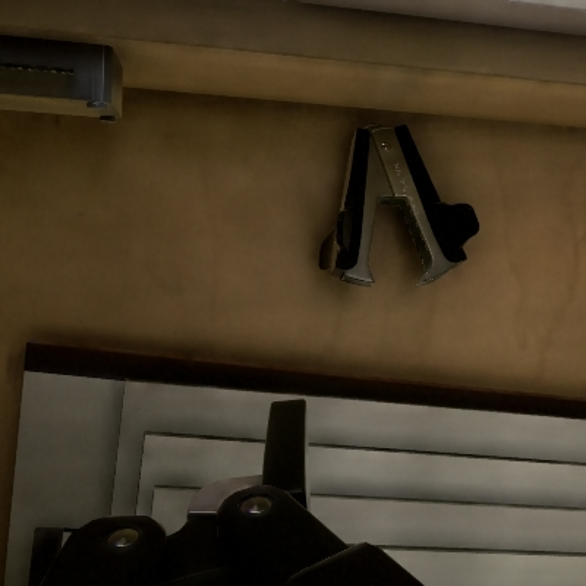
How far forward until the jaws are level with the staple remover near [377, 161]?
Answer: ~4.4 inches.
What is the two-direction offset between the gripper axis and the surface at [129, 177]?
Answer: Left 3.7 inches; up 1.4 inches.
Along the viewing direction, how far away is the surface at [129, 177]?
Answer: ~10.4 inches.
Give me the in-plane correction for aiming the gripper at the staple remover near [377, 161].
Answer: Left 0.4 inches; up 1.6 inches.
